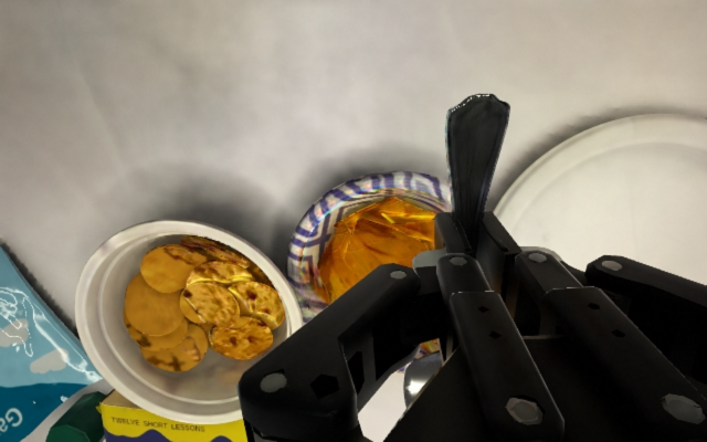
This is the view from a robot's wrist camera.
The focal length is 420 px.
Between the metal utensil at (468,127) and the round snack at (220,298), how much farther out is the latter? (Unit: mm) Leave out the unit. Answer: 163
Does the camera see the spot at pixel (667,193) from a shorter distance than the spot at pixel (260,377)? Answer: nope
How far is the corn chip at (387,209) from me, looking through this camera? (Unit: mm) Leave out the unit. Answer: 292
